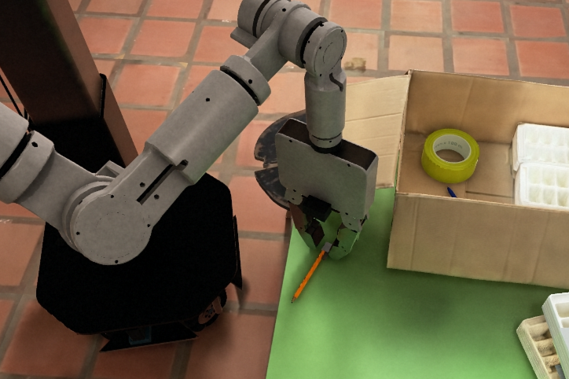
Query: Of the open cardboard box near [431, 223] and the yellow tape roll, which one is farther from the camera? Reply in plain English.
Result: The yellow tape roll is more distant.
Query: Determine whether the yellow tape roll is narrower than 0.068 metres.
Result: No.
